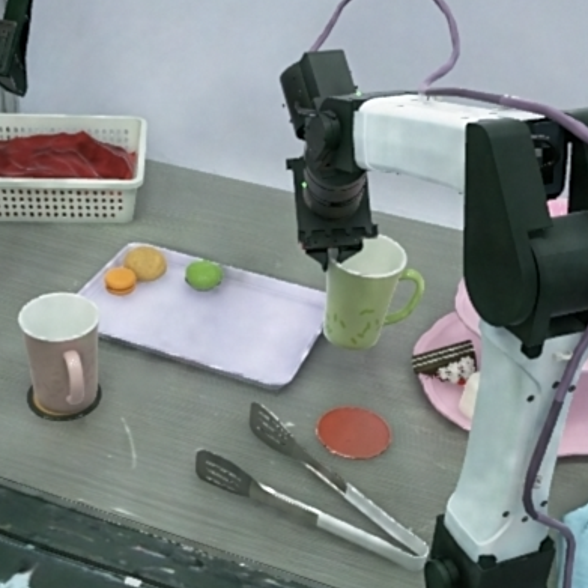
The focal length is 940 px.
distance from camera to the tan round bun @ (136, 259) (mm): 1231
the spot at pixel (121, 557) z-depth (mm): 868
farther of the spot at pixel (268, 205) and the pink mug @ (59, 364): spot at pixel (268, 205)
the green mug @ (372, 283) z-depth (mm): 990
